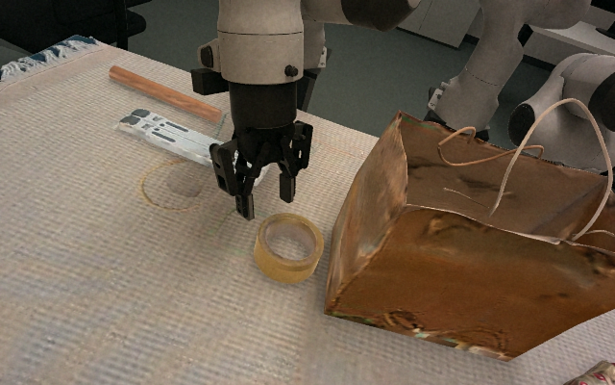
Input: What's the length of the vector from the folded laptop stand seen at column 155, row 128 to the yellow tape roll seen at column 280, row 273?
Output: 0.375 meters
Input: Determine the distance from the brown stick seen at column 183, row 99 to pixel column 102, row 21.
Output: 0.984 meters
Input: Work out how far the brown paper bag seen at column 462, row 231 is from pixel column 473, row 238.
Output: 0.013 meters
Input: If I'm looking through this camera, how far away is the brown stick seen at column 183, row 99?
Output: 0.760 meters
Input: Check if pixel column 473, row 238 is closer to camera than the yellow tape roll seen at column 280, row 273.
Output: Yes
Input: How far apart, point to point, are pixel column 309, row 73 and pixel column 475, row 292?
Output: 0.762 meters
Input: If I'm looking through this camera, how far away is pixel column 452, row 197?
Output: 0.555 meters
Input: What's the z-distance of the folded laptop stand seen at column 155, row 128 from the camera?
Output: 0.692 meters
